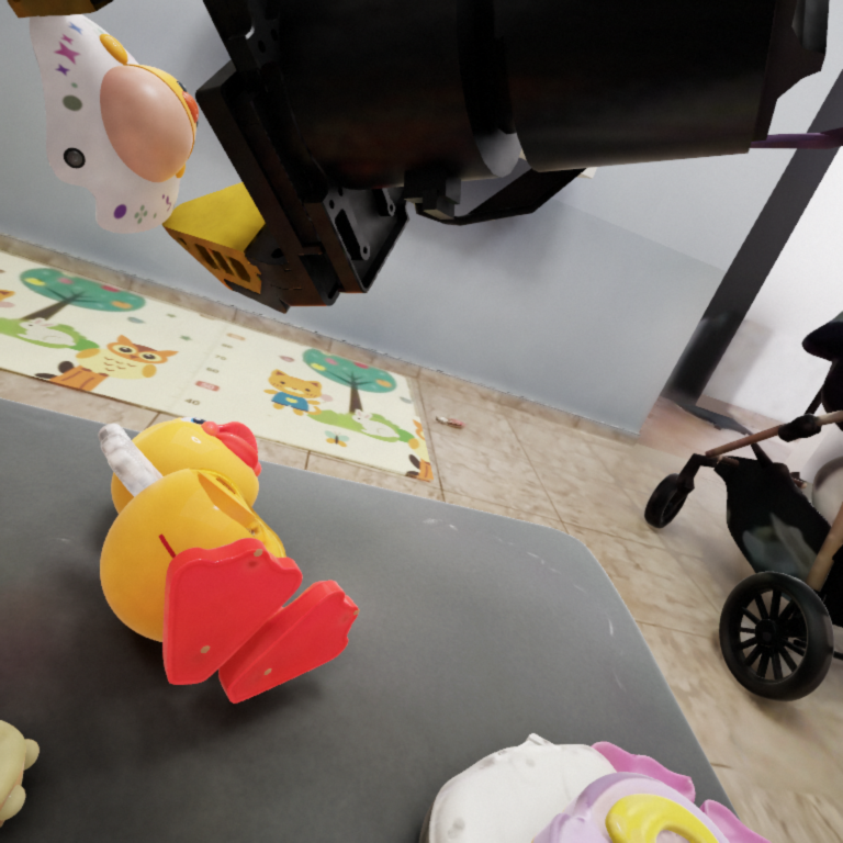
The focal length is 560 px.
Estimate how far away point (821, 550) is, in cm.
117.9
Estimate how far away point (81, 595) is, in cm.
30.4
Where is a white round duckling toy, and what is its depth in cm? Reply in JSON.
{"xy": [131, 168], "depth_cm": 18.6}
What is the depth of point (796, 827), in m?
0.902
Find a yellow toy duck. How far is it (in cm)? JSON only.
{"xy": [204, 565], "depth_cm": 21.6}
